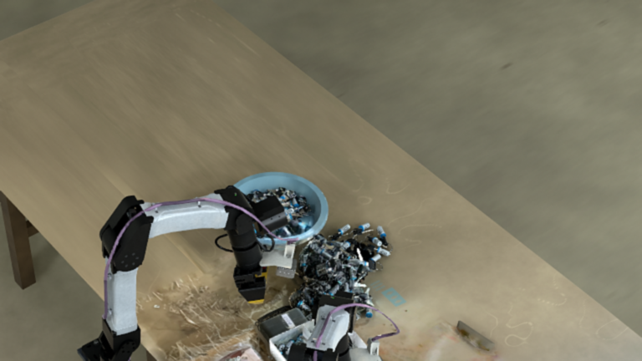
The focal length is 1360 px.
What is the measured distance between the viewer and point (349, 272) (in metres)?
3.182

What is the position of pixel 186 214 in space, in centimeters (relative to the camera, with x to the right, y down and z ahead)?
(-27.1, 6.8, 274.2)

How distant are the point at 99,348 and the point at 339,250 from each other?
2.005ft

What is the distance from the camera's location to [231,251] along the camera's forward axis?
2.922m

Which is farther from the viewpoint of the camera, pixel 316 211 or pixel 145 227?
pixel 316 211

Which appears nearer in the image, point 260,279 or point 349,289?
point 260,279

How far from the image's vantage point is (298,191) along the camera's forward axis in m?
3.366

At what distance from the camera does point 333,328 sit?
8.644 feet

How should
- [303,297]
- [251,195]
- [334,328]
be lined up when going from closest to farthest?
1. [334,328]
2. [303,297]
3. [251,195]

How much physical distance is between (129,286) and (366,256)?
0.697 metres

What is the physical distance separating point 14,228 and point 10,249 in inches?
4.90

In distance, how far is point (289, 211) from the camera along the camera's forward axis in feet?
10.775

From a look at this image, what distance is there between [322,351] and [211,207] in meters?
0.413

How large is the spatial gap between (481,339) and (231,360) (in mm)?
567

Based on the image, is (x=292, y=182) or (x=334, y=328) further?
(x=292, y=182)

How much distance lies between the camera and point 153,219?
8.834ft

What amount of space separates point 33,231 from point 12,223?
10.8cm

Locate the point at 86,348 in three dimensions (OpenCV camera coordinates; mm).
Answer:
(-521, 375, 3018)

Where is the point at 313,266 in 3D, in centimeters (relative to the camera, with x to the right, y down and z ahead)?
(-1.9, 20.4, 322.3)

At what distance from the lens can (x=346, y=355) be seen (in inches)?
110.64

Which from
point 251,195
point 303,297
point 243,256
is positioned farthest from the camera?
point 251,195

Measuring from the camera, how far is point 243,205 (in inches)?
110.14

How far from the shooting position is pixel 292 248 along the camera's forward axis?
2.919 metres
